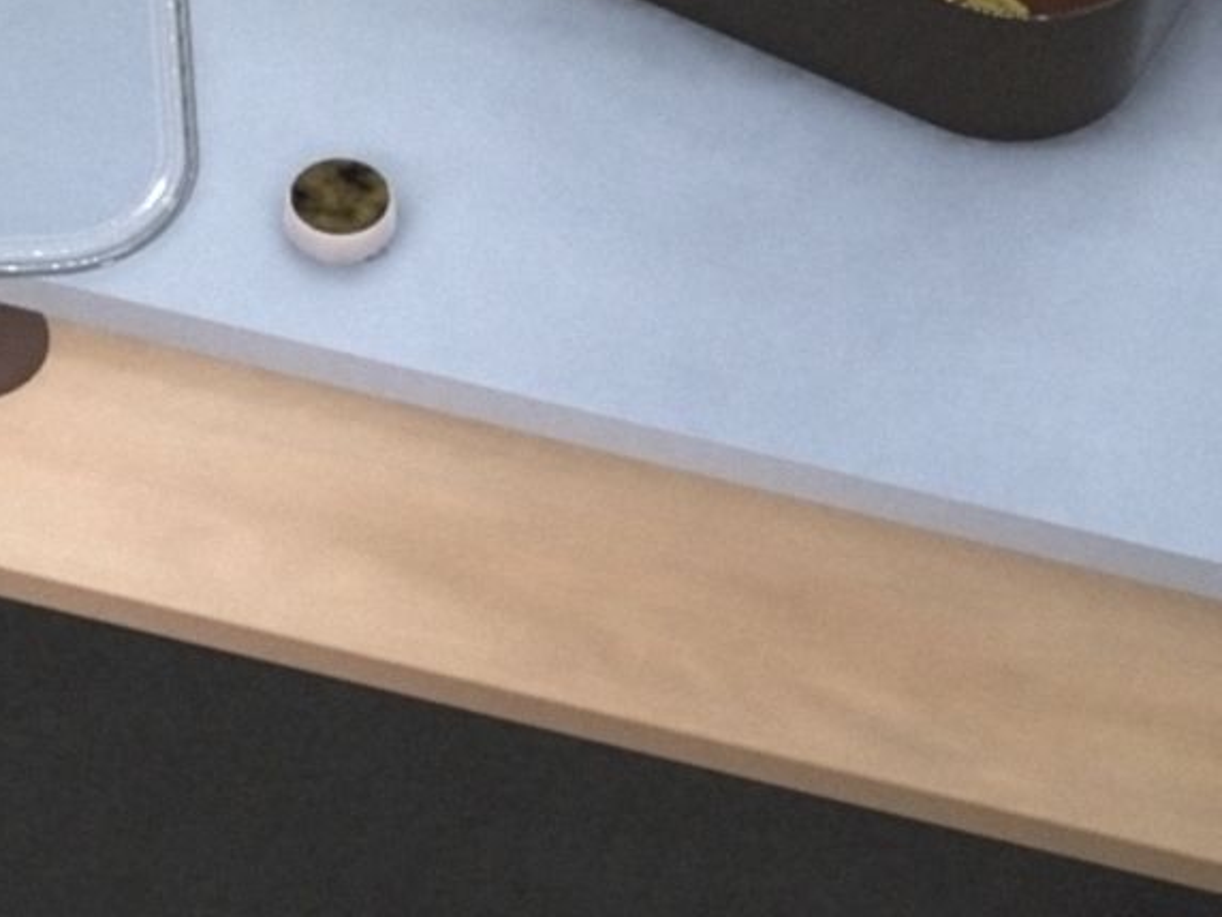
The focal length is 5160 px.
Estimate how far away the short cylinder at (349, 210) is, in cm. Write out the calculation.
Actual size ≈ 3.6 cm
Edge pixels: (286, 210), (395, 210)
Size in pixels = 395 − 286 = 109 px
Depth = focal length × actual size / size in pixels = 5160 × 3.6 / 109 = 170.4 cm
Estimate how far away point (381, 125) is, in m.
1.734
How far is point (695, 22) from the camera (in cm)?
176.4
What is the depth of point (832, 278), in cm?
169.4
